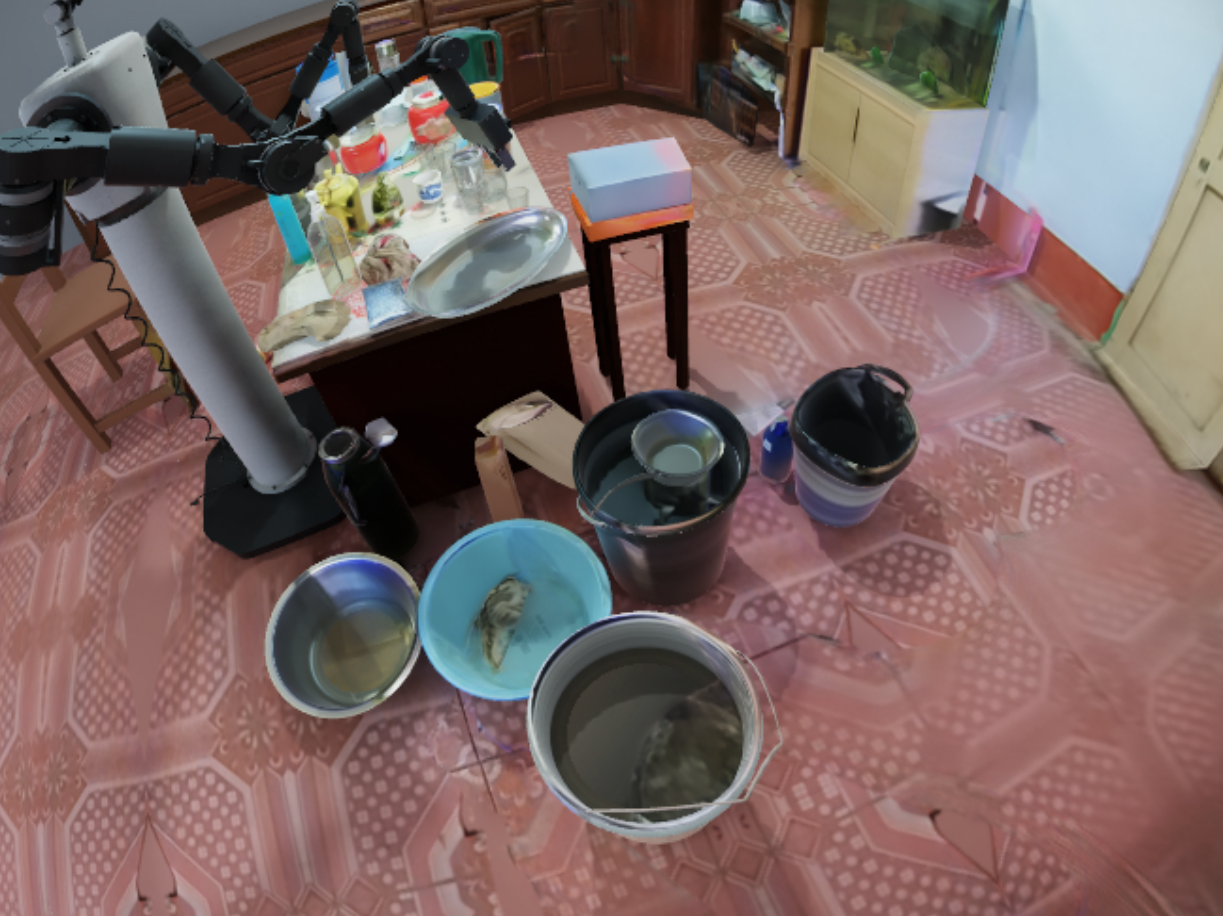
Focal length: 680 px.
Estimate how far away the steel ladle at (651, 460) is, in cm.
127.4
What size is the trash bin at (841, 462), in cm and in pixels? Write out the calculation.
Real size ≈ 32.7 cm
Opposite edges: (848, 367), (863, 519)
Size in the image = √((863 - 848)² + (519 - 367)²) = 153 px
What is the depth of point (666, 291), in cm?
161.4
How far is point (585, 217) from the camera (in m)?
1.255
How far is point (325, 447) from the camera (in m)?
1.171
